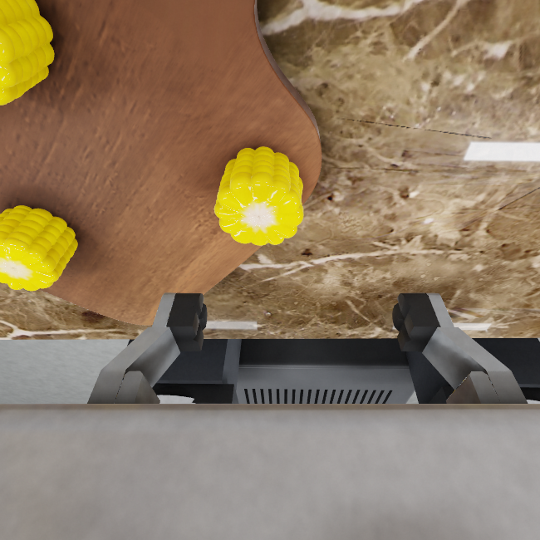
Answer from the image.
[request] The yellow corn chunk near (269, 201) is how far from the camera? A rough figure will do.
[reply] Estimated at 6 inches.
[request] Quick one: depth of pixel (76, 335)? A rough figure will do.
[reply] Estimated at 14 inches.
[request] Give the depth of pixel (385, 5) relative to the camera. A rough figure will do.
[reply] About 5 inches.
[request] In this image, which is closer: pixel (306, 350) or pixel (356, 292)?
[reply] Pixel (356, 292), it seems.
